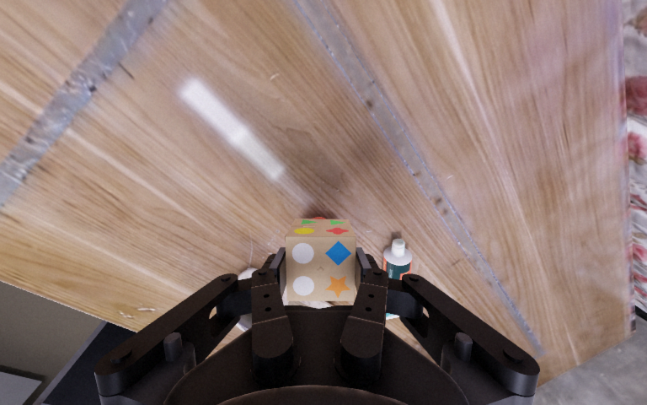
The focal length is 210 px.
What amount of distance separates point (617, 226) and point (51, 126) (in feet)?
2.75

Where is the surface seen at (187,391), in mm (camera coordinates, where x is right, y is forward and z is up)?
(-37, 57, -51)

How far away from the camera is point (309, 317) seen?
0.277 feet

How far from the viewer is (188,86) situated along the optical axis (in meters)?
0.20

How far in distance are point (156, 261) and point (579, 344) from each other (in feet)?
3.46

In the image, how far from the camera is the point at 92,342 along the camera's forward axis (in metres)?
0.44

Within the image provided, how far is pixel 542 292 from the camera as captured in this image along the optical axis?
45.1 cm

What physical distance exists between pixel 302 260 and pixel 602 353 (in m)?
1.12

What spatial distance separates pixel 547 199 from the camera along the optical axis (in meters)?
0.34

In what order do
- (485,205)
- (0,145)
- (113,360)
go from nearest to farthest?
(113,360) → (0,145) → (485,205)

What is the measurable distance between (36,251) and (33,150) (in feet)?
0.41

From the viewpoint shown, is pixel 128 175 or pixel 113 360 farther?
pixel 128 175

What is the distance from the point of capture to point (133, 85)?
0.627 ft

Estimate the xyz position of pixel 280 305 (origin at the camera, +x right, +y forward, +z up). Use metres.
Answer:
(-0.017, 0.083, -0.040)

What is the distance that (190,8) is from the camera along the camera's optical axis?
0.577ft

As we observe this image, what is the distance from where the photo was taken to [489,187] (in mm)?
308

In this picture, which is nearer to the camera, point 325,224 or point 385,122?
point 325,224
